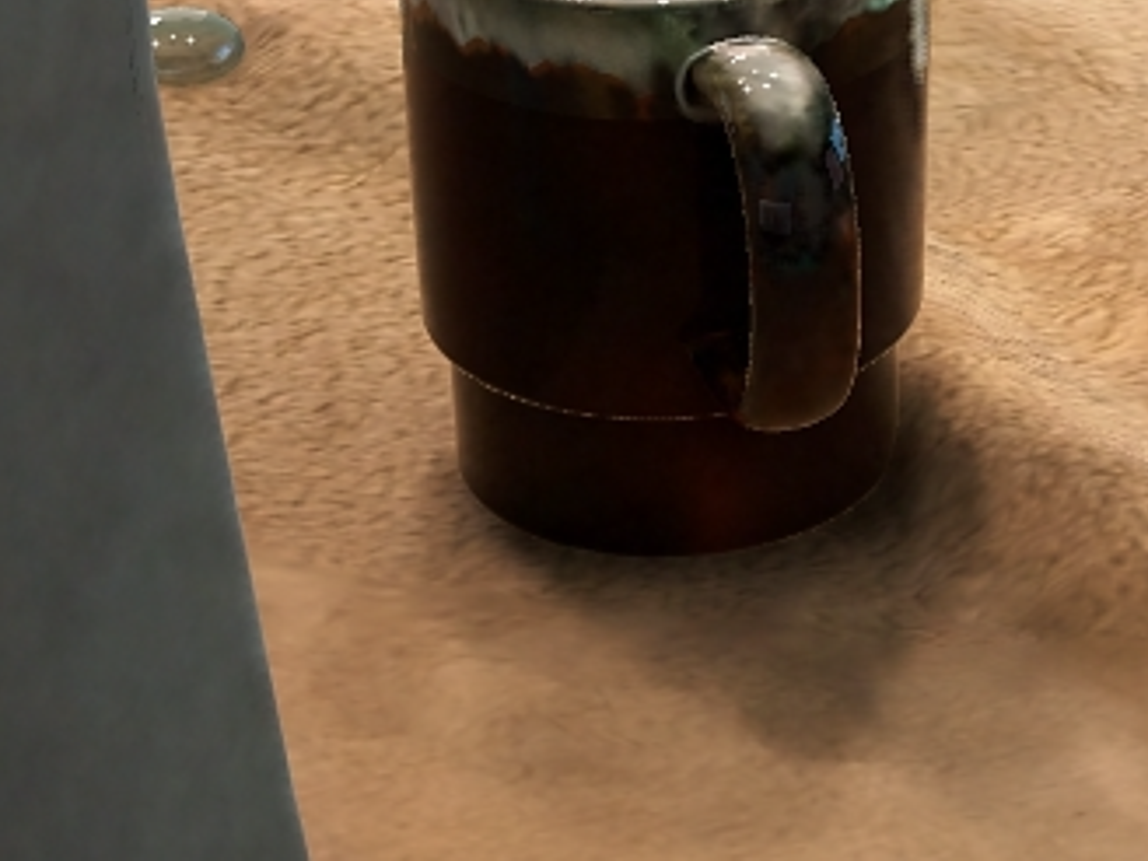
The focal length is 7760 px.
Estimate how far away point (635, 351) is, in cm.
104.1
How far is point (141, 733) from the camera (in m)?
0.583
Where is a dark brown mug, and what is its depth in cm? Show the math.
Location: (631, 222)
Opposite edges: (410, 169), (927, 169)
Apparent size = 927 − 410 = 517 px
Physical size ≈ 7.0 cm
Depth = focal length × physical size ÷ apparent size = 7760 × 7.0 ÷ 517 = 105.1 cm
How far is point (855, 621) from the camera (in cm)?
104.5
